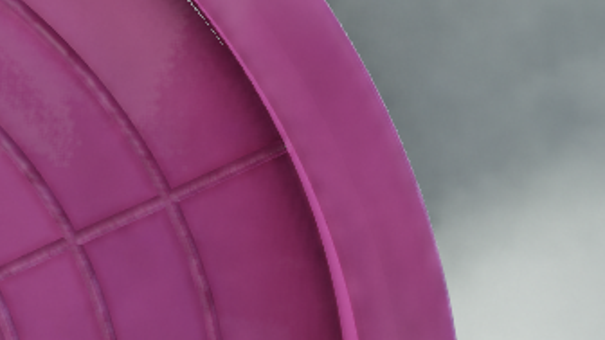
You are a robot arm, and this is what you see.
| the surface at (224, 225) depth value | 0.16 m |
| greater camera distance (the surface at (373, 214), the surface at (596, 125)) | the surface at (596, 125) |
| the surface at (598, 81) depth | 0.21 m |
